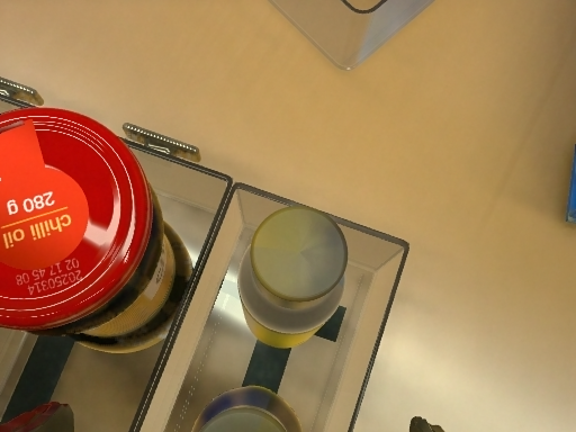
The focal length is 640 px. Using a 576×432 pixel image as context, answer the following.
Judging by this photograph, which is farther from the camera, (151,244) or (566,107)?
(566,107)

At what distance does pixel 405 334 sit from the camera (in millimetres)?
317

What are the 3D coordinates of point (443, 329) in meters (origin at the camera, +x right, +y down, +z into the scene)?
(0.078, 0.057, 0.318)

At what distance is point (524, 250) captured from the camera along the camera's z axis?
0.330 m

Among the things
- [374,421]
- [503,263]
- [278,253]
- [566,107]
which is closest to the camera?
[278,253]

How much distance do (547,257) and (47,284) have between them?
0.253 meters

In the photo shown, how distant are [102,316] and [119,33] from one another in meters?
0.205

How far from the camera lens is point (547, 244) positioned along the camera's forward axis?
1.088 feet

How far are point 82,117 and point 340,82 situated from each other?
0.189 meters

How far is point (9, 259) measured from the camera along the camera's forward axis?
0.179 meters

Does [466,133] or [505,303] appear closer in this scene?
[505,303]

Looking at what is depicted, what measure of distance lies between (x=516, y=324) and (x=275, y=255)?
7.66 inches

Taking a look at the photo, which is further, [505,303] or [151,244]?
[505,303]

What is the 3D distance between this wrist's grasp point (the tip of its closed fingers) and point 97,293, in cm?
6.5

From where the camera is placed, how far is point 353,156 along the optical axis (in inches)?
13.38

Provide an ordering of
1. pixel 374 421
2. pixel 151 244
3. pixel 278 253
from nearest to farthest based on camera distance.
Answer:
1. pixel 278 253
2. pixel 151 244
3. pixel 374 421

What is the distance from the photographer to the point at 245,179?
33.4 cm

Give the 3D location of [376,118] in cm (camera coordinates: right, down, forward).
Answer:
(4.8, -5.3, 34.6)

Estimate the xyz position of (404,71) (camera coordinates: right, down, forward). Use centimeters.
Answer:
(6.5, -8.1, 35.4)

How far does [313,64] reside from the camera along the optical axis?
353mm

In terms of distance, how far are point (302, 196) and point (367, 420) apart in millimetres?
116

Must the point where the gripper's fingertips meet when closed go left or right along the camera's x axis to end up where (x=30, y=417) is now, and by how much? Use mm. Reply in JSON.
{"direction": "left", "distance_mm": 43}

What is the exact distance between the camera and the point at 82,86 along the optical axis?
34.4 centimetres

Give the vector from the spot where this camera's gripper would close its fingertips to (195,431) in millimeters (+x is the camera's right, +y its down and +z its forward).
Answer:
(-21, 25, 60)

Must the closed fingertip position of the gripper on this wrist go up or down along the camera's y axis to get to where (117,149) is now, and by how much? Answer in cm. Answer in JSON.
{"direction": "up", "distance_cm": 6.1}

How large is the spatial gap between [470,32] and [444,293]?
0.496 feet

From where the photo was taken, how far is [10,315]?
17.5 cm
